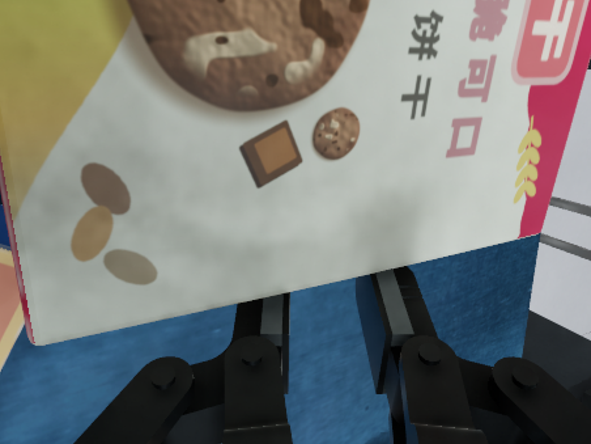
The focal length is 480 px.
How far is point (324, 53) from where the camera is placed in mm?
96

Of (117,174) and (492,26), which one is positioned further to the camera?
(492,26)

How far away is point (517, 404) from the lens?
0.097 m

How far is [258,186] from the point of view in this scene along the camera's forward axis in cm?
10.2

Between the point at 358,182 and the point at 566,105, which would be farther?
the point at 566,105

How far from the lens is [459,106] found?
119 millimetres

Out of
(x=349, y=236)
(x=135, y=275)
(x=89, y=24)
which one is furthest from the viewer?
(x=349, y=236)

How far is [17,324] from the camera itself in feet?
0.618

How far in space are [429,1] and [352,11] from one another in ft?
0.065

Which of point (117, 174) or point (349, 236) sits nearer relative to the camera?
point (117, 174)

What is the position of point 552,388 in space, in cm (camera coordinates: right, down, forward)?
(5.2, 3.4, 10.0)

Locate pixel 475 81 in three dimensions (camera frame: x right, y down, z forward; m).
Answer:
(0.044, -0.035, 0.118)

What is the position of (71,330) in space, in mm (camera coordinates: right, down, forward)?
(-45, 21, 95)

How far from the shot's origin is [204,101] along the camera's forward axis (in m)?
0.089

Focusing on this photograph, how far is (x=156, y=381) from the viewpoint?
0.098 meters

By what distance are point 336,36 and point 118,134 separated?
1.86 inches

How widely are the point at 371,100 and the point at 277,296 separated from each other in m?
0.053

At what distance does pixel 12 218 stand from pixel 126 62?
1.32 inches

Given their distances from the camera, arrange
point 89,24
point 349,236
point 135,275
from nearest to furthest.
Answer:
point 89,24
point 135,275
point 349,236

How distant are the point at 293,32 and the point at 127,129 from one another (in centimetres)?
3.7

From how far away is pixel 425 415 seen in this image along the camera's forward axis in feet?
0.311

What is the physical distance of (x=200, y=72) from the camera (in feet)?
0.283
